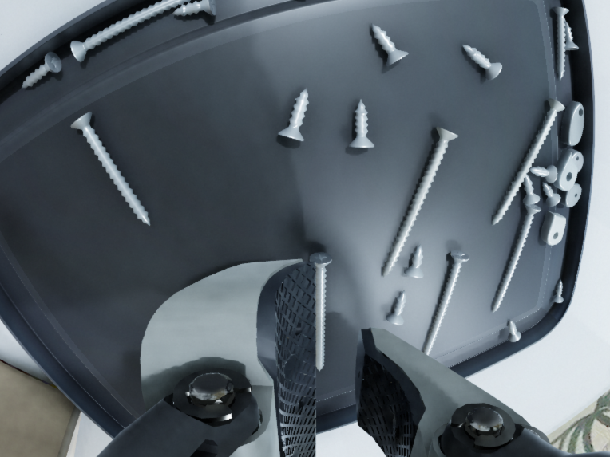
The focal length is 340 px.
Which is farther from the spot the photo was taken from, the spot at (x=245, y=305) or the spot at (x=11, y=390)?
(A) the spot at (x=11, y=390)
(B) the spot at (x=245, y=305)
(A) the spot at (x=11, y=390)

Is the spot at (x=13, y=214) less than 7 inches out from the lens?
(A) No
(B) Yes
(B) Yes

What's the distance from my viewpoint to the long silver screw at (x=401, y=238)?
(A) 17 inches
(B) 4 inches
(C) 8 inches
(B) 4 inches

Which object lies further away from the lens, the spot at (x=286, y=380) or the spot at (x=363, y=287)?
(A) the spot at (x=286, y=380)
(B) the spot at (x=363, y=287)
(B) the spot at (x=363, y=287)

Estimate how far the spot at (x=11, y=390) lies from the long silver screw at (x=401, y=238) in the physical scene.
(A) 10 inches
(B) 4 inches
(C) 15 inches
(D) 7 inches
(D) 7 inches

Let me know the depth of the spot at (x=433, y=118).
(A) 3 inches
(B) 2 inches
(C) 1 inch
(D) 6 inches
(A) 3 inches

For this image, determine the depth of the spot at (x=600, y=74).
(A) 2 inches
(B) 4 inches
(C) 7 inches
(B) 4 inches

